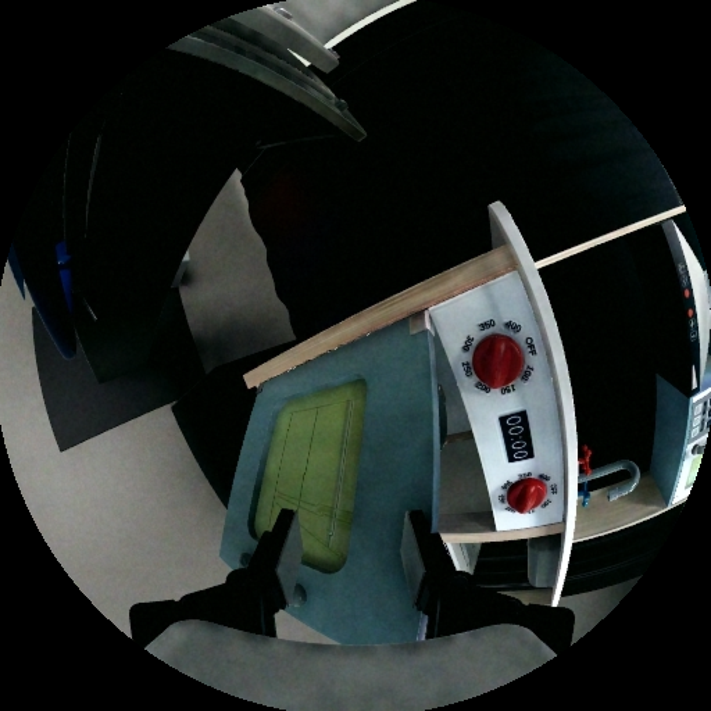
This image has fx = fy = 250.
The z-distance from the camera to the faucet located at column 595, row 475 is twenty-six centimetres.
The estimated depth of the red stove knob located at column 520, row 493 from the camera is sixteen centimetres.
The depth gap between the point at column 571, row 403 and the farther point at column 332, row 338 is eleven centimetres.
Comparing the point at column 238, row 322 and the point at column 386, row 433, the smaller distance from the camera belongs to the point at column 386, row 433.
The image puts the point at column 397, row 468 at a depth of fourteen centimetres.
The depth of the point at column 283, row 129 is twelve centimetres.
